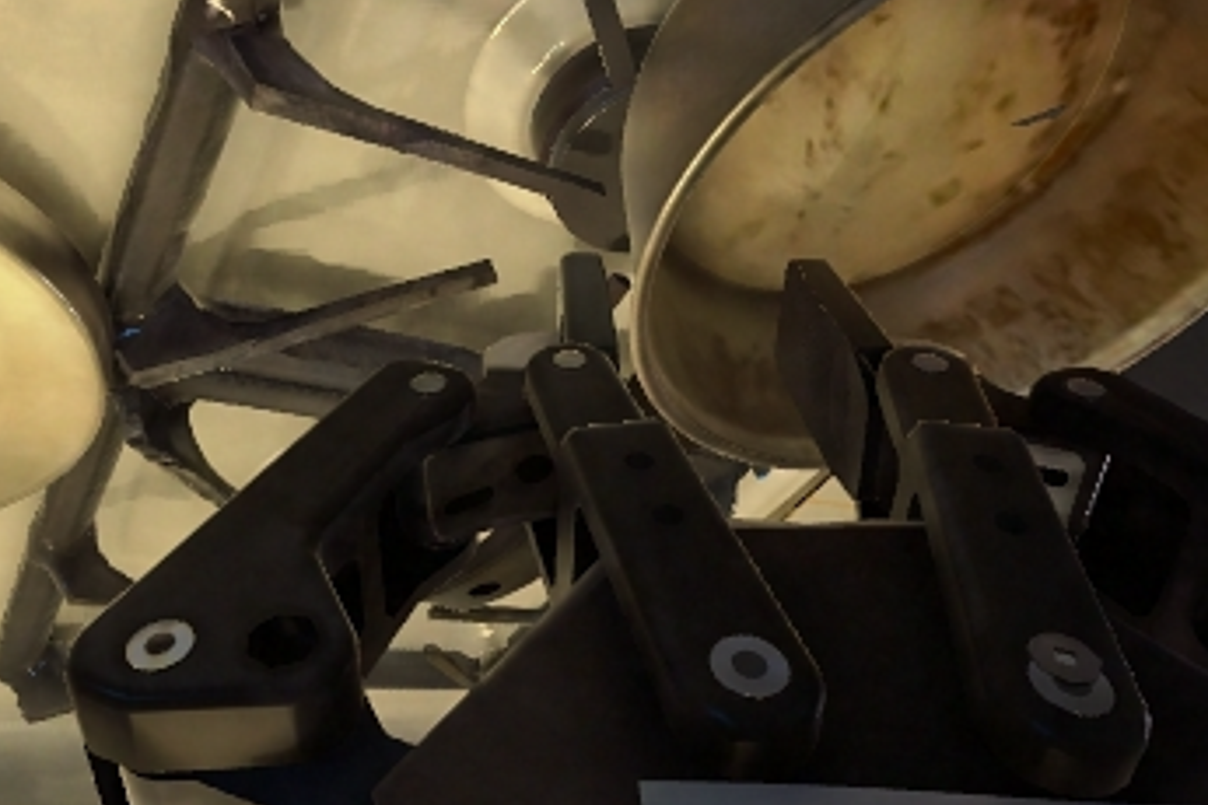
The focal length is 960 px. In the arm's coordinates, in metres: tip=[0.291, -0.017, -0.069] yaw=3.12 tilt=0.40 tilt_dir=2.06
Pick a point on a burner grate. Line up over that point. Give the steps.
Burner grate: at (141, 299)
Where the gripper would land: (663, 244)
Error right in the picture ≈ -0.118 m
Error up in the picture ≈ -0.072 m
Picture right, in the arm's axes = (cos(yaw), sin(yaw)) = (cos(3.12), sin(3.12)) = (-1.000, 0.022)
Picture up, in the arm's axes = (-sin(yaw), cos(yaw)) = (-0.022, -1.000)
Move = error right × picture right + error up × picture up = -0.118 × (-1.000, 0.022) + (-0.072) × (-0.022, -1.000) = (0.120, 0.069) m
Target = tip + move = (0.291, -0.017) + (0.120, 0.069) = (0.411, 0.052) m
Distance to move = √(0.120² + 0.069²) = 0.138 m
Lined up already (within 0.02 m)? 0.138 ≥ 0.02, so no
